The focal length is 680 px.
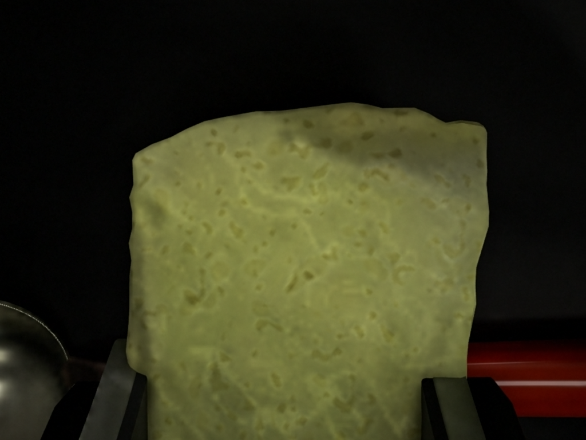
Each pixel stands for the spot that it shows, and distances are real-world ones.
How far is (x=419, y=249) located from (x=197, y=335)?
34mm

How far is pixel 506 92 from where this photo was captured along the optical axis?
0.134m

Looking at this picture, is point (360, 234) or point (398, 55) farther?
point (398, 55)

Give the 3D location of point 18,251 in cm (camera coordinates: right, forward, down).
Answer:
(-5.6, 13.9, 0.6)

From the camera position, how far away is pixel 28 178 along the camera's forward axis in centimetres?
13.5

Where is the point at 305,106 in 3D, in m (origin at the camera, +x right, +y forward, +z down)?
(0.002, 0.133, -0.022)

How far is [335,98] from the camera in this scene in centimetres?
13.3

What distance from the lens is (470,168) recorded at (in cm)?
9.6

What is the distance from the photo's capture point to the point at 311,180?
0.098 meters

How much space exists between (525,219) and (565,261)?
1.3 centimetres

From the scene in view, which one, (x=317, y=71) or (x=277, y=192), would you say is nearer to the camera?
(x=277, y=192)

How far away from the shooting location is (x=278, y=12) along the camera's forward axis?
129mm

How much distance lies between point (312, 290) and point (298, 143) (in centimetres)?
2.1

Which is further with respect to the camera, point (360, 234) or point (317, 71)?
point (317, 71)

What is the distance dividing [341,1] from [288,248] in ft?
0.184

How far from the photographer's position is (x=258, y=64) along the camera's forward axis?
0.430ft

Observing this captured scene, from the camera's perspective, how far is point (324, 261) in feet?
0.322
